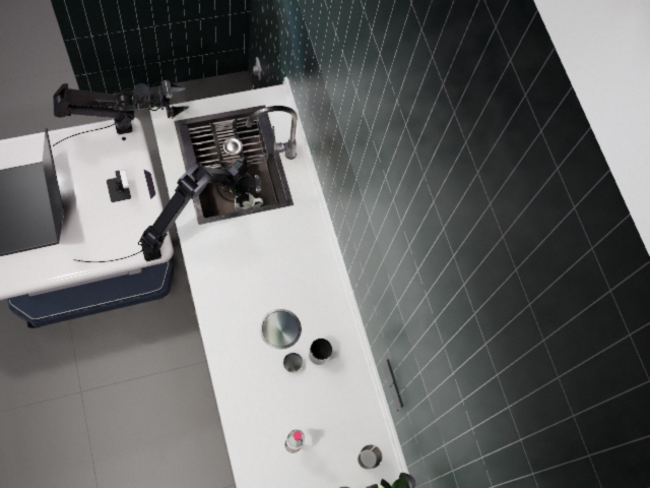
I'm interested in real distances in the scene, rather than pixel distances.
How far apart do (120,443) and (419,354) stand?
6.069 ft

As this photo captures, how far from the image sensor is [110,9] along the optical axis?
3.72 metres

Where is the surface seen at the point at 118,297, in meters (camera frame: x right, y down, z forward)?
(-0.983, 0.254, 3.724)

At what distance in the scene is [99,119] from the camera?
4.27 metres

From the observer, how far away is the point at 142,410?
371.0 cm

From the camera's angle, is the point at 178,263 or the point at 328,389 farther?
the point at 178,263

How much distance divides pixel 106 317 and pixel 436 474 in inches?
78.84

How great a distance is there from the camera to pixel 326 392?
3.00 metres

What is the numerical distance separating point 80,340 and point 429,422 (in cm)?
202.2

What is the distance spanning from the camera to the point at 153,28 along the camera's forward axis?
3934 millimetres

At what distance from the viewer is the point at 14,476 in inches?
139.30

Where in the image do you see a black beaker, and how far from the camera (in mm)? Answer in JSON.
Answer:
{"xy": [319, 347], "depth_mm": 3059}

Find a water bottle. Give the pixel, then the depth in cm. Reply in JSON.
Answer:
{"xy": [294, 446], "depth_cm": 274.9}

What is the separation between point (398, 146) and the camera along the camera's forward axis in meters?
2.18

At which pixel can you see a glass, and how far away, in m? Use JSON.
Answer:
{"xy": [372, 454], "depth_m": 2.924}

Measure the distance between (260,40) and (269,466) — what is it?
6.899 feet

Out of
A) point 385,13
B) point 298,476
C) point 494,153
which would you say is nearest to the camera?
point 494,153

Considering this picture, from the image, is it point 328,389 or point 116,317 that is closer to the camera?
point 328,389

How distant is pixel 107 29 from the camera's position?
384.5 centimetres

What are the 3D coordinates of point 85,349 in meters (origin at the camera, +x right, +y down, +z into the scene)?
(-1.158, 0.509, 3.790)
